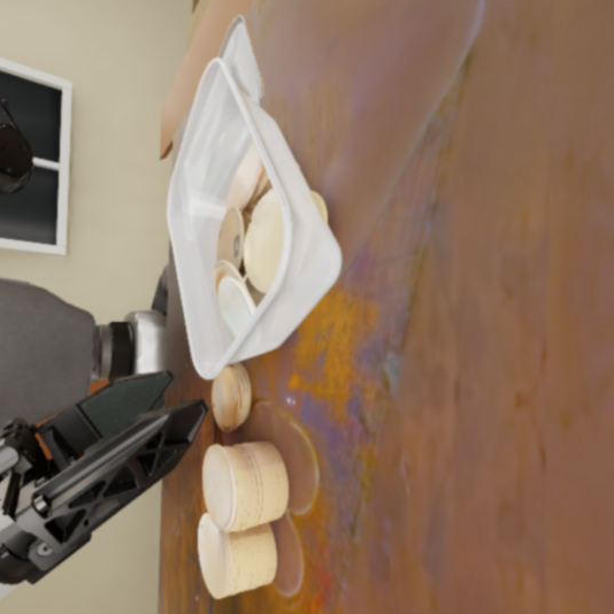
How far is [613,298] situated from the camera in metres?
0.107

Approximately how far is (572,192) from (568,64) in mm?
38

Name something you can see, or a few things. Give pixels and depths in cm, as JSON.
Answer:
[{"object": "clear plastic container", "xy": [320, 255], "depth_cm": 16.6}]

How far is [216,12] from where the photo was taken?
3.750ft

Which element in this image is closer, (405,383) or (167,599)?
(405,383)

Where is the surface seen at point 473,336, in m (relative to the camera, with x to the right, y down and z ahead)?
(0.054, 0.013, 0.133)

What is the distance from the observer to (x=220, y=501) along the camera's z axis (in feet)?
0.633

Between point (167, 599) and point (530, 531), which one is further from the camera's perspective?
point (167, 599)

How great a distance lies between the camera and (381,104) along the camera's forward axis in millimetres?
178

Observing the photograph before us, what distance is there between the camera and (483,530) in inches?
4.82

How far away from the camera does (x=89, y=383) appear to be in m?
0.426

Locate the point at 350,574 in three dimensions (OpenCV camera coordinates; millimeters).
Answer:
(17, 132, 163)

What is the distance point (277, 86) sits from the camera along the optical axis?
0.837 feet

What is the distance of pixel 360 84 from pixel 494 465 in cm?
17.8

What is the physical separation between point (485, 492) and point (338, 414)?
0.072 meters

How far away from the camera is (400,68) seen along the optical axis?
0.171 meters

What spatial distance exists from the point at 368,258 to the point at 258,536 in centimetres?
18.1
